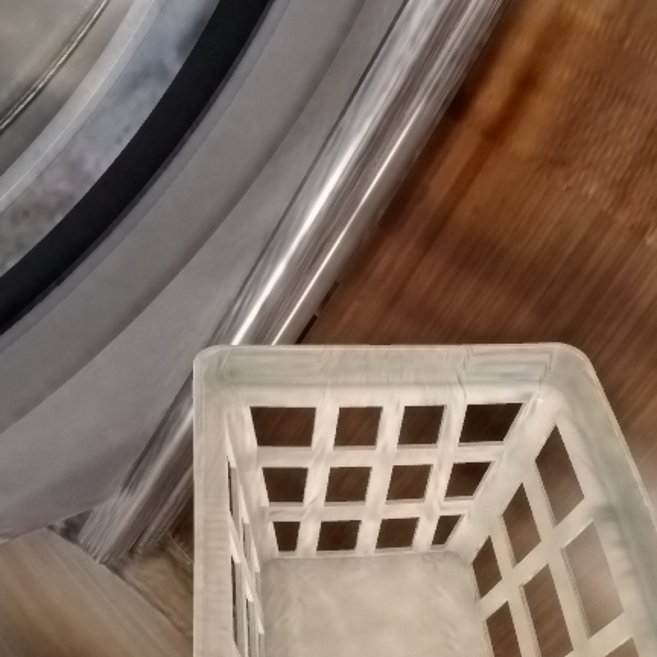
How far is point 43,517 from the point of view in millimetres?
237

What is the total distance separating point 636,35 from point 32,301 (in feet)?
0.57

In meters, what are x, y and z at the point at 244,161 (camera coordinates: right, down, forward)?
(-0.015, -0.031, 0.143)

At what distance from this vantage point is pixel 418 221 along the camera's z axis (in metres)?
0.25

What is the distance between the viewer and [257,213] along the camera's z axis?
0.692ft

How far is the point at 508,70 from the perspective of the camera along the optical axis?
22.4cm

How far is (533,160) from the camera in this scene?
0.739 ft

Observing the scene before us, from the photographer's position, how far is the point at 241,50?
146 millimetres

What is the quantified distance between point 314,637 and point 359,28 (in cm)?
15.6

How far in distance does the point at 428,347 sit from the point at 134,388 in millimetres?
86

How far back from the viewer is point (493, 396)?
0.659ft

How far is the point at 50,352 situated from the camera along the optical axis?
0.456 ft

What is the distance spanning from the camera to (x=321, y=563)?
21.6 cm

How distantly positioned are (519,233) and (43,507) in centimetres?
16.7

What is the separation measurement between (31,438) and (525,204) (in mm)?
155

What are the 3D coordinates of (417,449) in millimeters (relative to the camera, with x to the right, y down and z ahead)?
(23, 31, 205)

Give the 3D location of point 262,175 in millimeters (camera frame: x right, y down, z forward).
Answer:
(-17, -39, 199)
